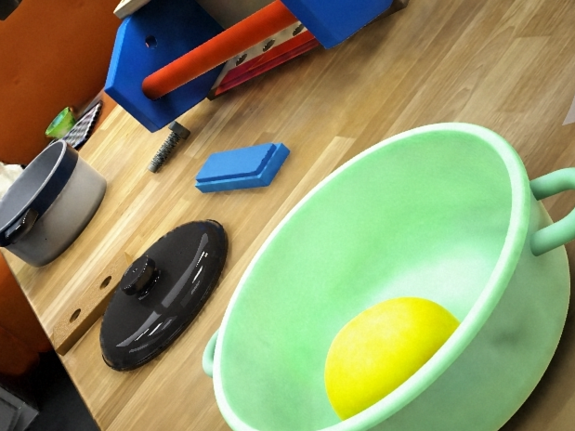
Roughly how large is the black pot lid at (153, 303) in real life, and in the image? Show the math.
True size ≈ 12.2 cm
Opposite edges: (107, 365), (215, 221)
Apparent size = √((215 - 107)² + (365 - 221)²) = 180 px
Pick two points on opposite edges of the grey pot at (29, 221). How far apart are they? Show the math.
True size ≈ 11.6 cm
Opposite edges: (11, 252), (85, 160)
Apparent size = √((85 - 11)² + (252 - 160)²) = 118 px
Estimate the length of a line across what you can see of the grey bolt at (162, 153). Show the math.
True size ≈ 5.1 cm
Opposite edges: (151, 171), (182, 125)
Apparent size = √((182 - 151)² + (171 - 125)²) = 55 px
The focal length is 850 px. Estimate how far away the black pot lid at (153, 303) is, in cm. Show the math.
Depth = focal length × true size / apparent size = 850 × 12.2 / 180 = 57.6 cm
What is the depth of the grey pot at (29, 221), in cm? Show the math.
Depth = focal length × true size / apparent size = 850 × 11.6 / 118 = 83.6 cm
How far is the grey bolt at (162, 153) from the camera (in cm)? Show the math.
Depth = focal length × true size / apparent size = 850 × 5.1 / 55 = 78.8 cm
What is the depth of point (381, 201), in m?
0.40
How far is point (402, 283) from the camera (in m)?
0.40
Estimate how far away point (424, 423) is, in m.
0.28
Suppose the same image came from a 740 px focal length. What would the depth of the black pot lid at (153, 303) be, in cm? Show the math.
Depth = focal length × true size / apparent size = 740 × 12.2 / 180 = 50.2 cm
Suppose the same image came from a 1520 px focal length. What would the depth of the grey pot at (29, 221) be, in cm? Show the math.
Depth = focal length × true size / apparent size = 1520 × 11.6 / 118 = 149.4 cm
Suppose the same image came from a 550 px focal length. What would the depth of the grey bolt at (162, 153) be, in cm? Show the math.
Depth = focal length × true size / apparent size = 550 × 5.1 / 55 = 51.0 cm
